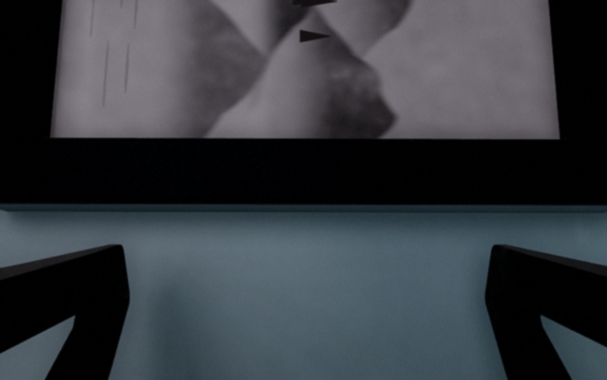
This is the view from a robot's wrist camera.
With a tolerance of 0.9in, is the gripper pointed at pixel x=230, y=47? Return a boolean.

False

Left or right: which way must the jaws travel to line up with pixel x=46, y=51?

left

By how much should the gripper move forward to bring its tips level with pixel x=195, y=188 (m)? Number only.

0.010

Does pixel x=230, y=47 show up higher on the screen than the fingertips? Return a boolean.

True

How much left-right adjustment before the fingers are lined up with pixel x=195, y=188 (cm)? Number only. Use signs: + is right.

-2.5

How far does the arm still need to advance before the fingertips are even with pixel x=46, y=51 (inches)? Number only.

1.1

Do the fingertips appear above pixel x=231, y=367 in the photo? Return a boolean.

True

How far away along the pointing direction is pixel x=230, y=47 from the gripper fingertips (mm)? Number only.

33

